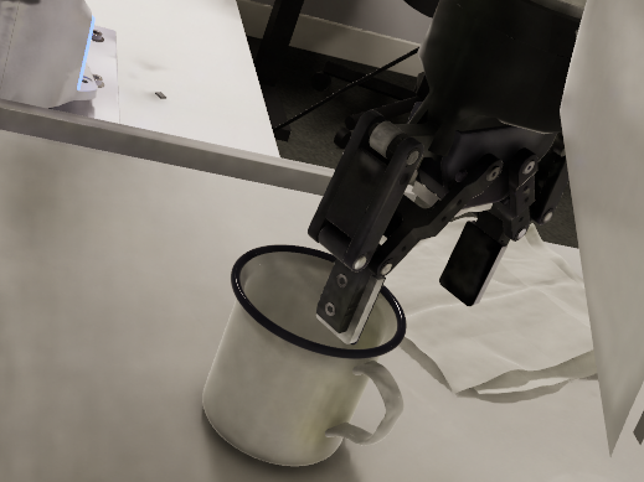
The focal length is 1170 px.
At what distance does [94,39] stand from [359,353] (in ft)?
2.828

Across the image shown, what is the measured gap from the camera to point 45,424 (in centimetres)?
56.9

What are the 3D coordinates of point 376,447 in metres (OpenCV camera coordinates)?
(0.030, 0.114, 0.642)

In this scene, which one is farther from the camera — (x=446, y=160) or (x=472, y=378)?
(x=472, y=378)

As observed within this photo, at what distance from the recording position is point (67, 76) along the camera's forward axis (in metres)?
1.129

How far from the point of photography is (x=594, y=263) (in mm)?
278

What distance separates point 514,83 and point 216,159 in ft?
2.012

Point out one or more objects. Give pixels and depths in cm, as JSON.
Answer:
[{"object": "white mug", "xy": [298, 403], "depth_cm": 57.7}]

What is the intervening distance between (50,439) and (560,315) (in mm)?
395

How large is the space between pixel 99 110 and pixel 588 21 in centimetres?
92.4

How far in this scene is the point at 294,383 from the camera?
1.874ft

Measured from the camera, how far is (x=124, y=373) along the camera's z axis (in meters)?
0.623

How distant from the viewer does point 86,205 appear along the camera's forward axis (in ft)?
2.481

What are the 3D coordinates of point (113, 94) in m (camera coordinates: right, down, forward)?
(-0.217, -0.153, 1.225)

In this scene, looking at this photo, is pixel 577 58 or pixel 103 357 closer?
pixel 577 58

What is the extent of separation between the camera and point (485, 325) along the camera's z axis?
2.556 feet

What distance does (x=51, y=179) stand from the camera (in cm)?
76.9

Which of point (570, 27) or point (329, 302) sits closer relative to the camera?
point (570, 27)
